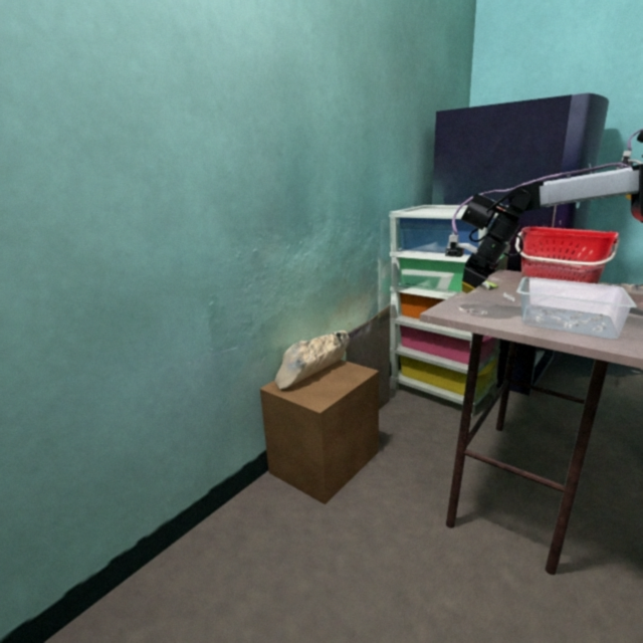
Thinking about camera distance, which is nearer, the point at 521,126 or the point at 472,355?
the point at 472,355

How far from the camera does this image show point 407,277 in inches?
74.46

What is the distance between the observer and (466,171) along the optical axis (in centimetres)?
188.2

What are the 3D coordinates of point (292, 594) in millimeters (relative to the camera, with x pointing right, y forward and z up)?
(-76, 1125, -727)

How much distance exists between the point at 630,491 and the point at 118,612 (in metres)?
1.60

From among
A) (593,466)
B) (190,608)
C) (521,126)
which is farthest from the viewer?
(521,126)

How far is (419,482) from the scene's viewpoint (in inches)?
58.82

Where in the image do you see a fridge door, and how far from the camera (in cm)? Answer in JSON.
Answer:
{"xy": [581, 152], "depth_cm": 161.0}

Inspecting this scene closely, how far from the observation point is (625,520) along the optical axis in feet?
4.26

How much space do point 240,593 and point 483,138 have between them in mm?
1885

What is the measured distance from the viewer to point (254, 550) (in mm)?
1261

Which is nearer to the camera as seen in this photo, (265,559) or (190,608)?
(190,608)

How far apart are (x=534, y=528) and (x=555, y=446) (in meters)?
0.47

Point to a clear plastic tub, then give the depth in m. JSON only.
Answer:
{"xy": [580, 310], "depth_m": 0.937}

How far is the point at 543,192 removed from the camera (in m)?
0.93

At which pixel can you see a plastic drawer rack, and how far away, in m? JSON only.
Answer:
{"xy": [455, 397], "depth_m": 1.885}

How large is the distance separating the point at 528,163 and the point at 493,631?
1.62m

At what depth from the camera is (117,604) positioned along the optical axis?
112.0cm

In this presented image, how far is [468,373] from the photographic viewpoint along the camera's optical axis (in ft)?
3.78

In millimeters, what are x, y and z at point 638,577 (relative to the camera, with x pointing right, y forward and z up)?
(846, 1126, -682)
